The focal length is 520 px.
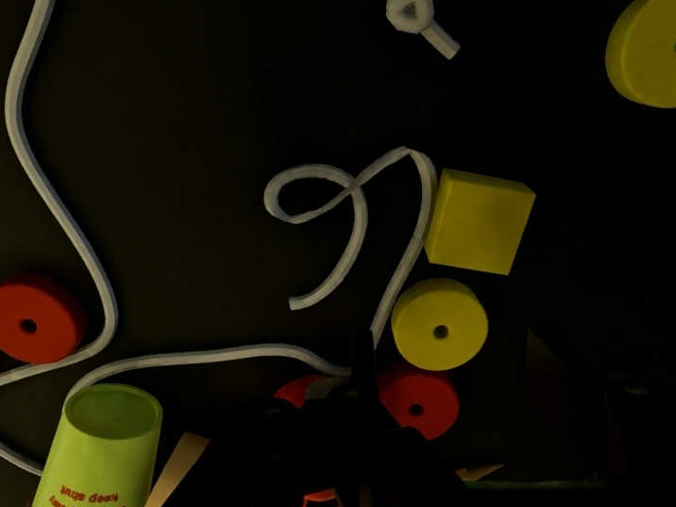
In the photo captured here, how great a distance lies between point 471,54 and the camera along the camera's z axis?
6.39 inches

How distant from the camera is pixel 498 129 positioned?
0.171 m

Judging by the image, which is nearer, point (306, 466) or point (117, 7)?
point (306, 466)

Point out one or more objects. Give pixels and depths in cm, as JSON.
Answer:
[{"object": "white cord", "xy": [15, 120], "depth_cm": 16.2}, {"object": "small yellow block", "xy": [473, 215], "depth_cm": 16.6}]

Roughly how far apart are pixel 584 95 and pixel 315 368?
0.135 metres

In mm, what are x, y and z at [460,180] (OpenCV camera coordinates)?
(38, -22, 162)

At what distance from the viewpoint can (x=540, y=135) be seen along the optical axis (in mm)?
172

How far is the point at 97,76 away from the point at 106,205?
4.3cm

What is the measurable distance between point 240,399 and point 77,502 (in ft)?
0.228

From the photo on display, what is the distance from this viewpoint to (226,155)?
0.567 ft

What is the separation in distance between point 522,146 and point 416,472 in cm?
12.3

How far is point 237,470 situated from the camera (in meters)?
0.094

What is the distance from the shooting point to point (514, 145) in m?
0.173

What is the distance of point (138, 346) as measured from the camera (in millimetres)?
202

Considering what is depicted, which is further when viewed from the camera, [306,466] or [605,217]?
[605,217]

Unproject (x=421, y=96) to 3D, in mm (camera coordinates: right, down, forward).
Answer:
(26, -49, 167)

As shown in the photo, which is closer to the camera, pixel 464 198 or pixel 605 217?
pixel 464 198

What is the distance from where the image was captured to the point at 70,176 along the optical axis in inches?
6.88
